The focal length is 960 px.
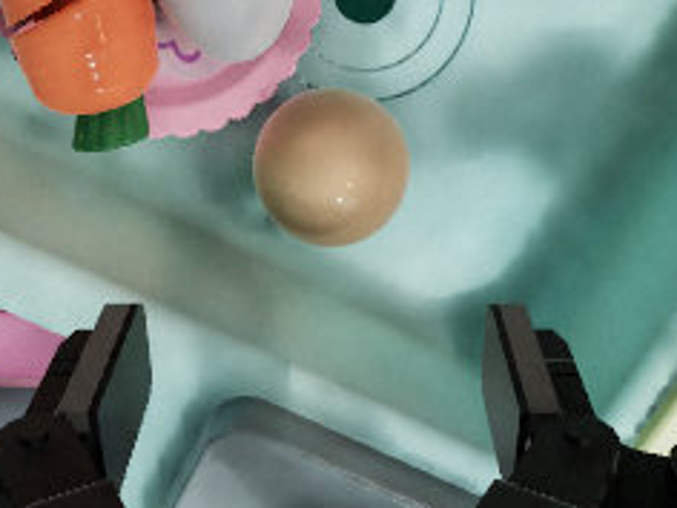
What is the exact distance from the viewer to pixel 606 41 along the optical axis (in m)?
0.27

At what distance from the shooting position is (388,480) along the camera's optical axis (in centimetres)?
23.4

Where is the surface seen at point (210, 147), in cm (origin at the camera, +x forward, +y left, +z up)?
(28.0, 3.7, 3.1)

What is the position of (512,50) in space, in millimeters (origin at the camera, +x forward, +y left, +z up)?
(270, -49, 58)

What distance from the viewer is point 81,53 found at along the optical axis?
229 mm

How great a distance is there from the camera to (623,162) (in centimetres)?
27.9

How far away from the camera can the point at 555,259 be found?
29.1 centimetres

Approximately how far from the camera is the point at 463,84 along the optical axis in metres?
0.27

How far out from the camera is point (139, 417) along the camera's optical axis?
184 mm

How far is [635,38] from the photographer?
0.27 metres

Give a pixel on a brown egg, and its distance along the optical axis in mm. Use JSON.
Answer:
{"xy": [345, 165], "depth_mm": 241}
